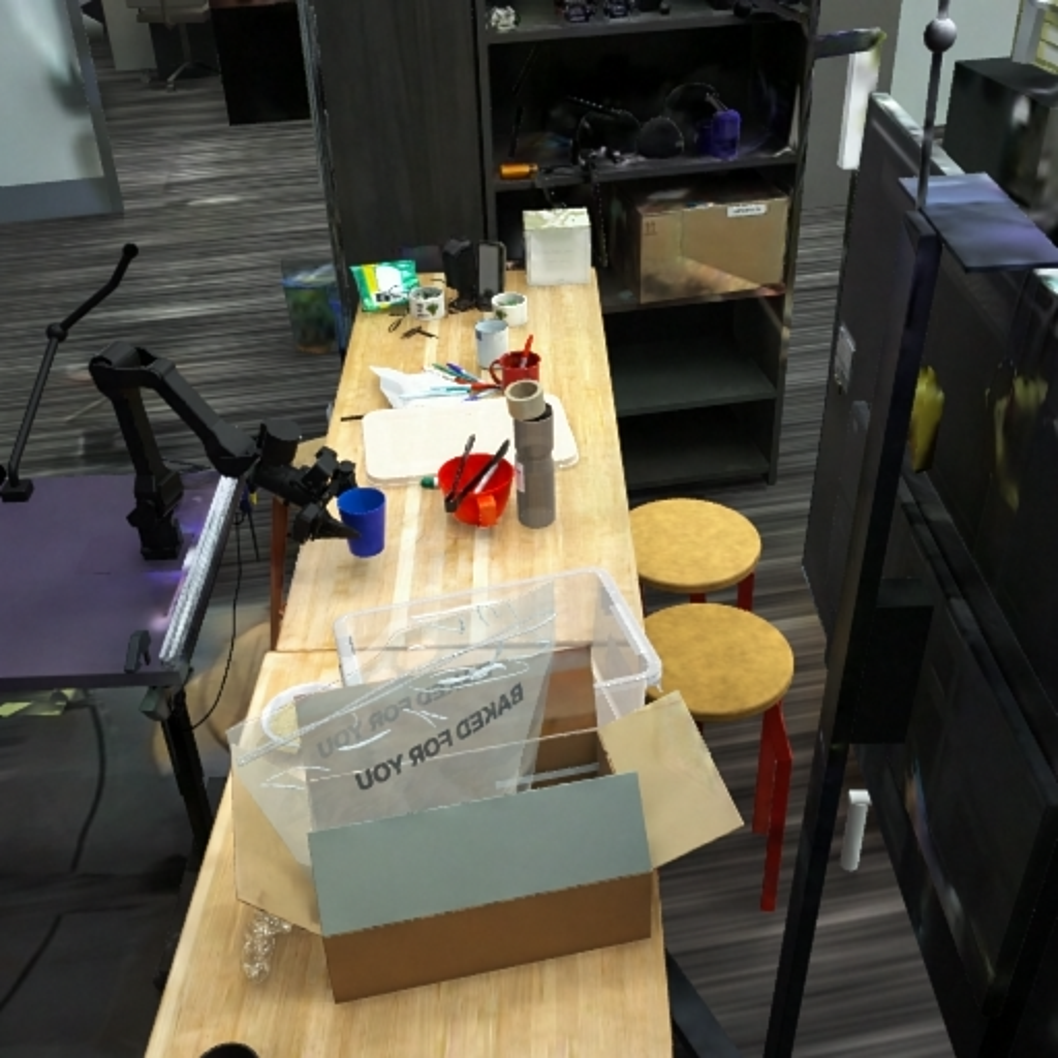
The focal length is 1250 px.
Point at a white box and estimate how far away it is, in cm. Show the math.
Pixel: (569, 246)
Opposite edges: (556, 211), (559, 284)
Span in pixels = √((559 − 556)² + (284 − 211)²) = 73 px
True span ≈ 18.1 cm
Distance from the camera = focal length × true span ÷ span in pixels = 1250 × 18.1 ÷ 73 = 309.9 cm
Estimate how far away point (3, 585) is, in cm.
224.0
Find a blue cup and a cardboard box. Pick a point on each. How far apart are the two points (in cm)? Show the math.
Blue cup: at (364, 511), depth ≈ 214.7 cm
Cardboard box: at (420, 881), depth ≈ 140.8 cm
Difference across the image ≈ 45.4 cm
Depth difference = 214.7 − 140.8 = 73.9 cm
Distance = √(difference across the image² + depth difference²) = √(45.4² + 73.9²) = 86.7 cm
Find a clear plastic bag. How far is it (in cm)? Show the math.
Pixel: (362, 759)
Opposite edges: (252, 797), (551, 665)
Span in pixels = √((551 − 252)² + (797 − 665)²) = 327 px
True span ≈ 37.5 cm
Distance from the camera = focal length × true span ÷ span in pixels = 1250 × 37.5 ÷ 327 = 143.3 cm
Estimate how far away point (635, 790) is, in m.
1.45
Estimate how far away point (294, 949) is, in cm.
152.2
